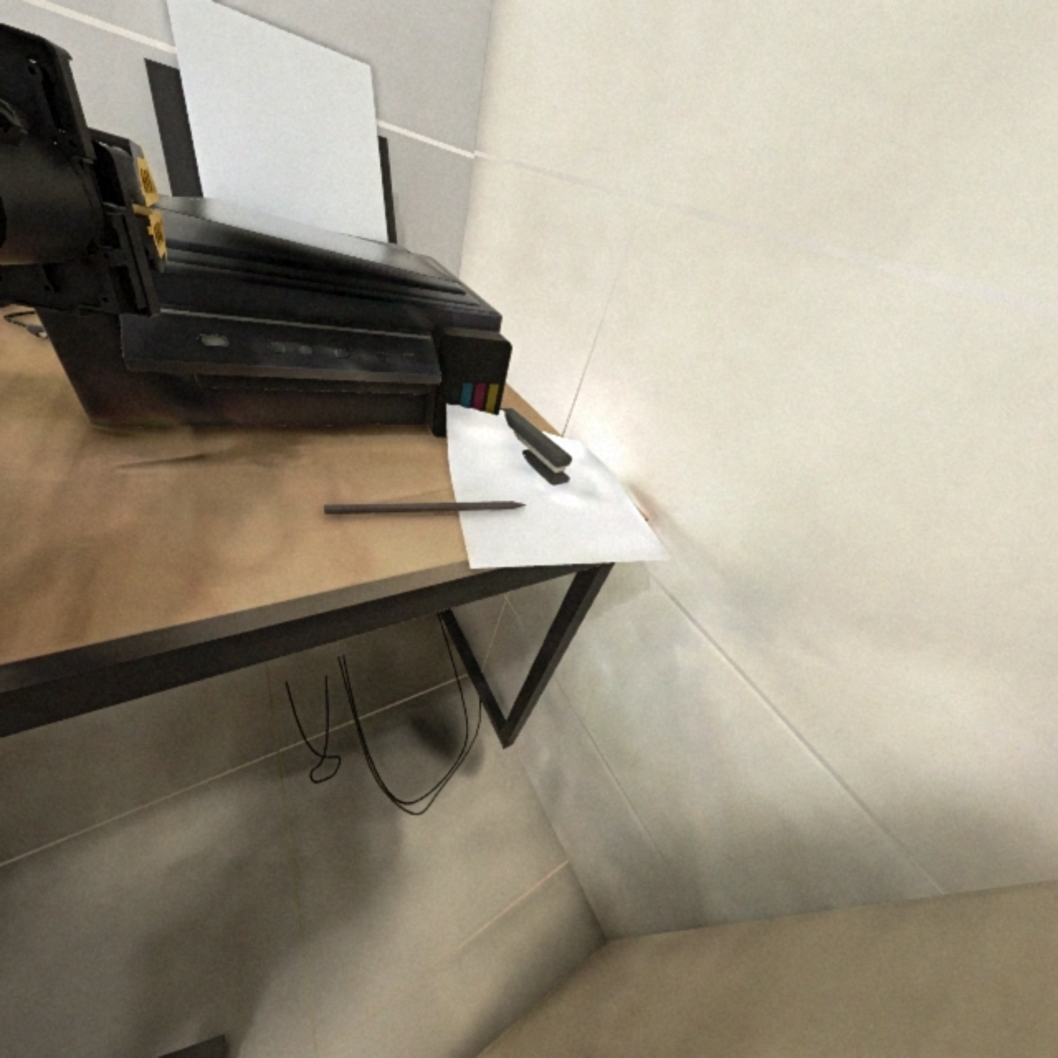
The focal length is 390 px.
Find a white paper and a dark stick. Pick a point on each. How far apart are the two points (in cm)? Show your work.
White paper: at (561, 519), depth ≈ 40.3 cm
Dark stick: at (509, 503), depth ≈ 38.6 cm
Gap in the image plane ≈ 5.5 cm
Depth gap = 40.3 − 38.6 = 1.7 cm
Total distance = √(gap in the image plane² + depth gap²) = √(5.5² + 1.7²) = 5.8 cm
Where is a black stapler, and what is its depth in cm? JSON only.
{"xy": [549, 463], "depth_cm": 44.5}
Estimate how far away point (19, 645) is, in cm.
20.9
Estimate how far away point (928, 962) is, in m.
0.240
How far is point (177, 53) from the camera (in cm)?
43.2
